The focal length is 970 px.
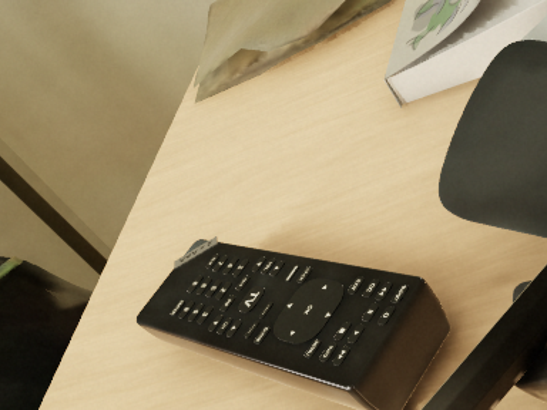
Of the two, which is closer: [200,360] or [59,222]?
[200,360]

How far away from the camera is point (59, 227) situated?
1264mm

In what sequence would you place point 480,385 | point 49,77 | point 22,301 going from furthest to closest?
point 49,77, point 22,301, point 480,385

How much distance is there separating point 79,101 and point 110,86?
0.066 m

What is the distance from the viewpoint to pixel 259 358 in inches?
15.41

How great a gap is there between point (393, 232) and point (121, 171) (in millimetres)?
1099

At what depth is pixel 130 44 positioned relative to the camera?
1.319 meters

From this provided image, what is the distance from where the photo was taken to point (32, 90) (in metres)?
1.424

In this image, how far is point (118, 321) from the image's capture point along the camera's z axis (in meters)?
0.530

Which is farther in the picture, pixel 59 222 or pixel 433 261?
pixel 59 222

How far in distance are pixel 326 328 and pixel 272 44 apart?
29.0cm

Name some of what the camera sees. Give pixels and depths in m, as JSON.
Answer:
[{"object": "remote control", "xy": [369, 358], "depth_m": 0.354}]

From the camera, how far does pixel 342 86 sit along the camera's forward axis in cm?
57.0

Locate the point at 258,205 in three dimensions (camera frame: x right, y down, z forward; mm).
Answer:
(-8, 0, 530)

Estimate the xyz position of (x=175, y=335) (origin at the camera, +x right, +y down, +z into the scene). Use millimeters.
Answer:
(-44, 59, 439)

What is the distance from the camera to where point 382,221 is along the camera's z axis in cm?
45.5

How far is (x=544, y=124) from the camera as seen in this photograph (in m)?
0.374

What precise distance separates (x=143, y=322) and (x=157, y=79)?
0.925 metres
